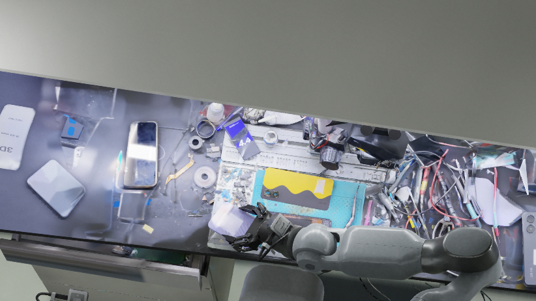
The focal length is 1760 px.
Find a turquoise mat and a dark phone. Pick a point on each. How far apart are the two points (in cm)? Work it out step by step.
Turquoise mat: pixel (339, 197), depth: about 409.5 cm
Dark phone: pixel (147, 165), depth: about 414.2 cm
Gap across the image: about 45.5 cm
Depth gap = 414.2 - 409.5 = 4.7 cm
Total distance = sqrt(gap across the image^2 + depth gap^2) = sqrt(45.5^2 + 4.7^2) = 45.7 cm
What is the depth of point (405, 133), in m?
3.932
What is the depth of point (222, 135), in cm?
416.2
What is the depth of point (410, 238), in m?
3.685
